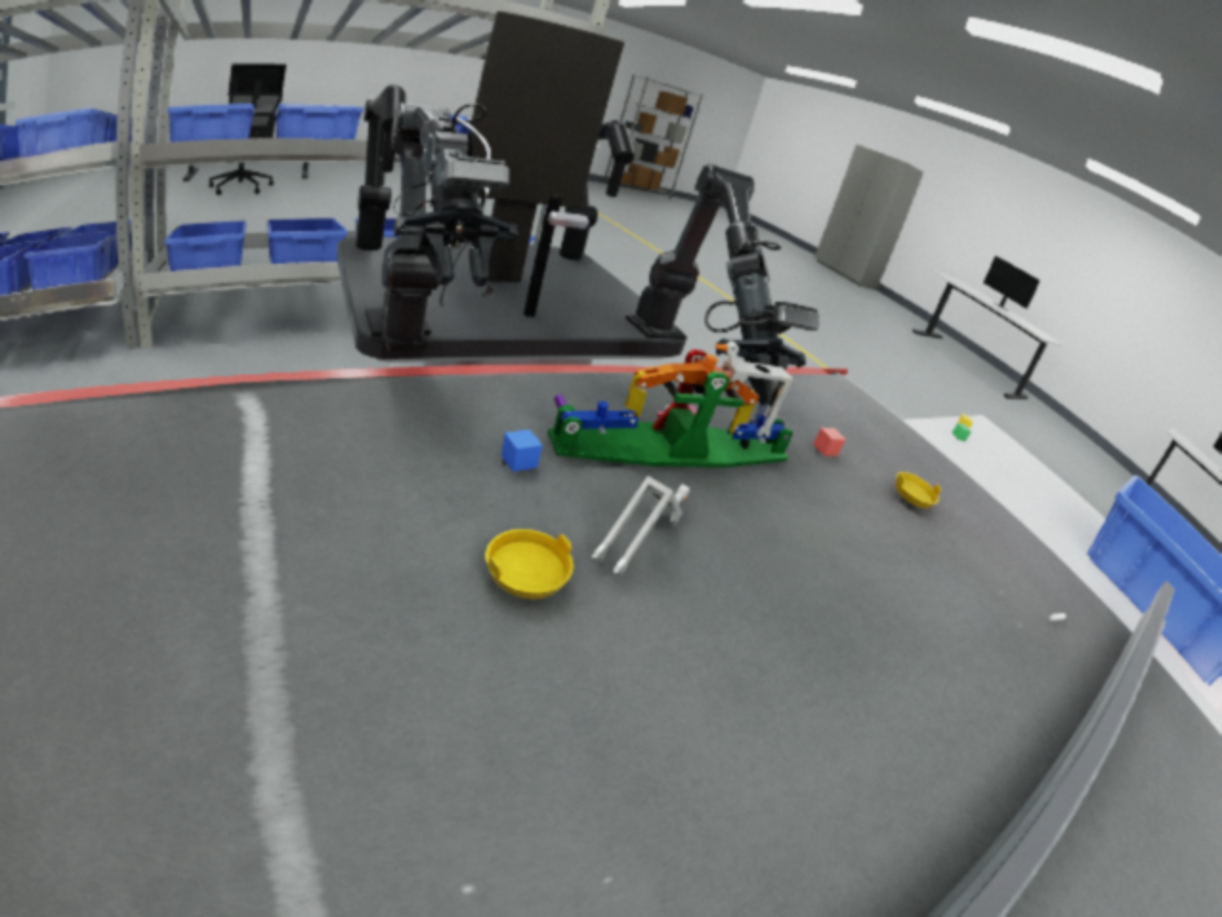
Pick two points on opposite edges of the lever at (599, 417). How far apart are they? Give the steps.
Physical size ≈ 10.3 cm
Edge pixels: (561, 417), (637, 417)
Size in the image = 637 - 561 = 76 px
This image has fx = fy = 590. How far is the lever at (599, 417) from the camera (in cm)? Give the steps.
Distance = focal length · physical size / size in the image = 590 · 10.3 / 76 = 80.0 cm
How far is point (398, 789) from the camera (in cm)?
36.5
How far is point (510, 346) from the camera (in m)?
1.13
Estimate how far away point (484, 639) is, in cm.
50.5
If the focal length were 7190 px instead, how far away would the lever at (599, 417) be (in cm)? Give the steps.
Distance = focal length · physical size / size in the image = 7190 · 10.3 / 76 = 974.4 cm
